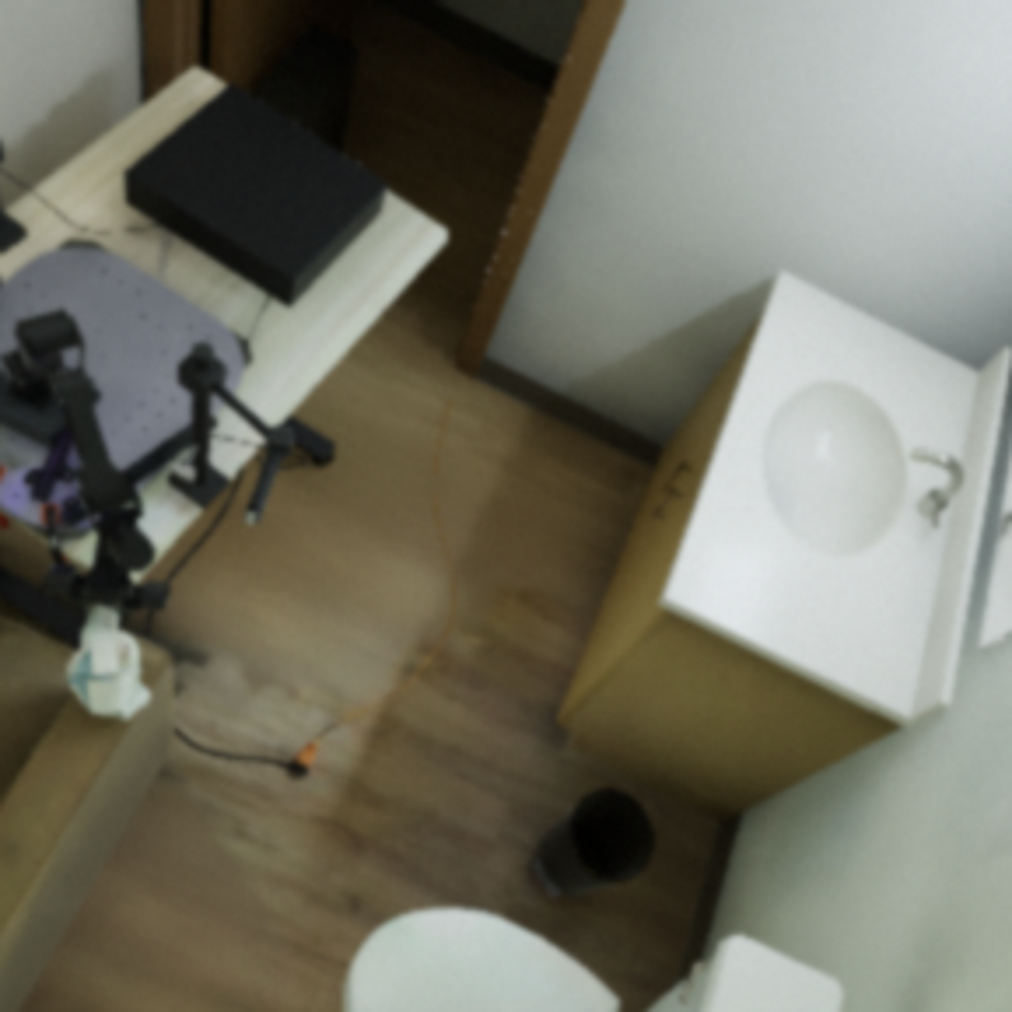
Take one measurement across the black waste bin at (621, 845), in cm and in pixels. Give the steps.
Actual span ≈ 22.0 cm
Opposite edges: (578, 802), (606, 885)
Apparent span = √((606 − 578)² + (885 − 802)²) = 88 px
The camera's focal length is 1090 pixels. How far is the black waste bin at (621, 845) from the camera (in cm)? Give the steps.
Distance from the camera = focal length × actual span / apparent span = 1090 × 22.0 / 88 = 272.5 cm
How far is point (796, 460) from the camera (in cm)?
247.9
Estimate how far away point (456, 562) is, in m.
2.929
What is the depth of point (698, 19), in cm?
211.2
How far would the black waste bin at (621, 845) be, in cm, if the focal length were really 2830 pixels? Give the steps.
Distance from the camera = focal length × actual span / apparent span = 2830 × 22.0 / 88 = 707.5 cm
